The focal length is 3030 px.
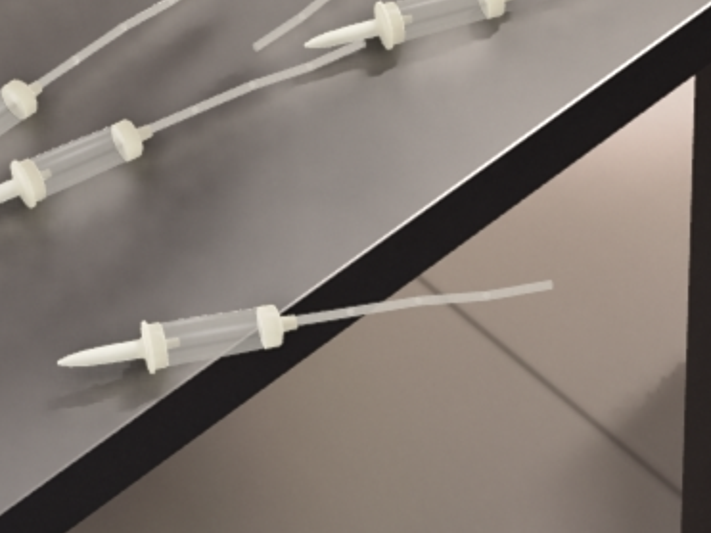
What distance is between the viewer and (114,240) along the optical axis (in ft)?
3.467

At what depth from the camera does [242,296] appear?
103.6cm

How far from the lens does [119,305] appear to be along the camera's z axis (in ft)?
3.402

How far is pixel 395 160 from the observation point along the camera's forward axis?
107.3 cm

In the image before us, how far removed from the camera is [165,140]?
3.564 feet

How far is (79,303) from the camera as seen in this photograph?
103.9 centimetres

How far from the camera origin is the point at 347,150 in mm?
1077

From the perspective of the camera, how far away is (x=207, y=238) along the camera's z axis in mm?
1054

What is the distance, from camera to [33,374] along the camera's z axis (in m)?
1.019
